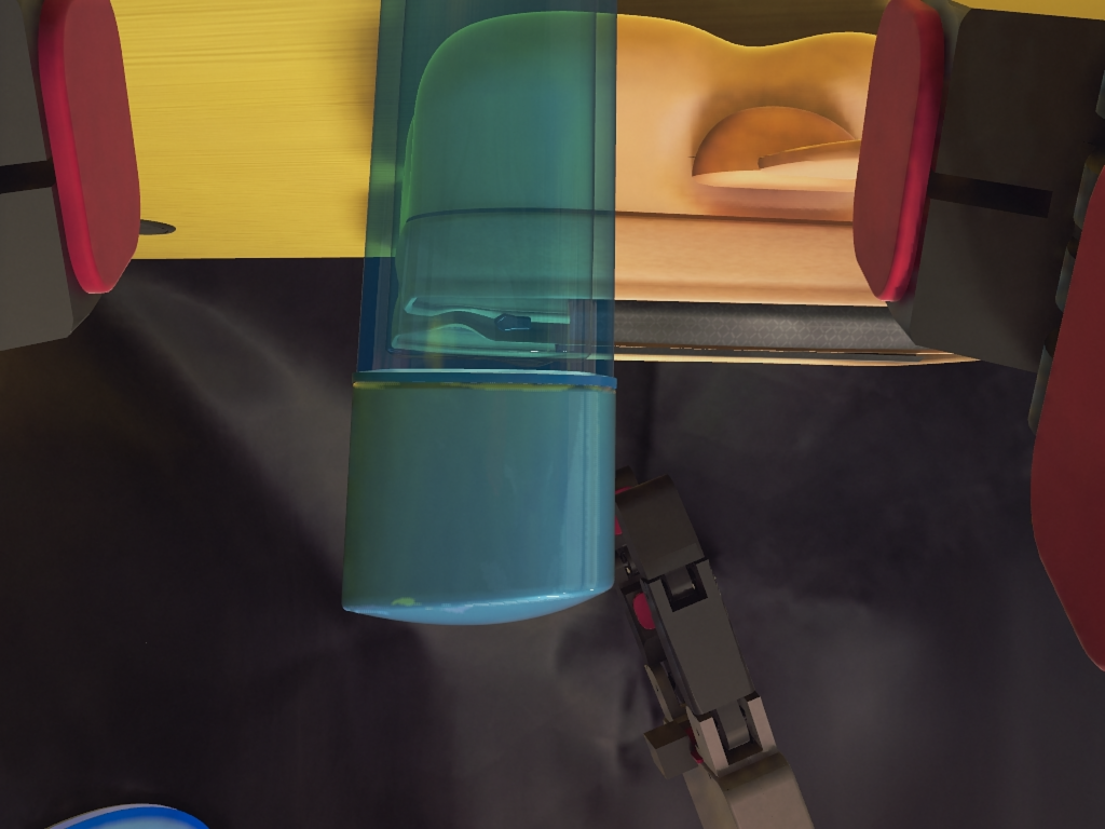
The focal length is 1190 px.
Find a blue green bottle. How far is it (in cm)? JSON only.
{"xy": [463, 189], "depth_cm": 16.8}
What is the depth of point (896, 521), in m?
1.047
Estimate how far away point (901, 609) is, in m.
1.043
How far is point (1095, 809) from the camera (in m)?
0.988
